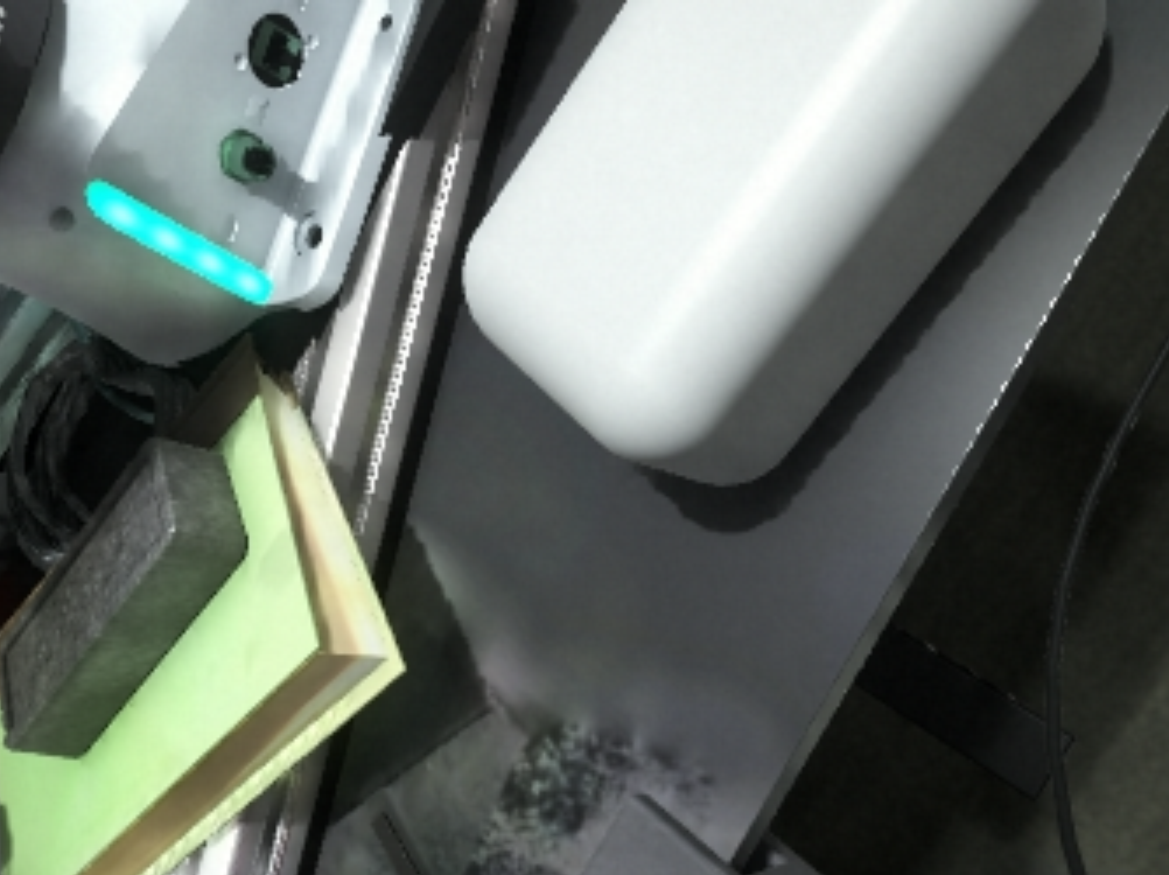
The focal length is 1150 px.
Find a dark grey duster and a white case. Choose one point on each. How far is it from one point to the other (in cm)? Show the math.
Dark grey duster: at (78, 617), depth ≈ 40.4 cm
White case: at (831, 127), depth ≈ 28.8 cm
Difference across the image ≈ 27.5 cm
Depth difference = 40.4 - 28.8 = 11.6 cm
Total distance = √(difference across the image² + depth difference²) = √(27.5² + 11.6²) = 29.8 cm
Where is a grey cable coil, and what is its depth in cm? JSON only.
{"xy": [36, 544], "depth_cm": 55.3}
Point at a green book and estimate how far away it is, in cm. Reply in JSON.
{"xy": [103, 824], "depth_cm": 41.8}
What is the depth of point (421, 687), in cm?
45.9
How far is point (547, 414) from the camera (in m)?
0.440
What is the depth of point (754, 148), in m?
0.295
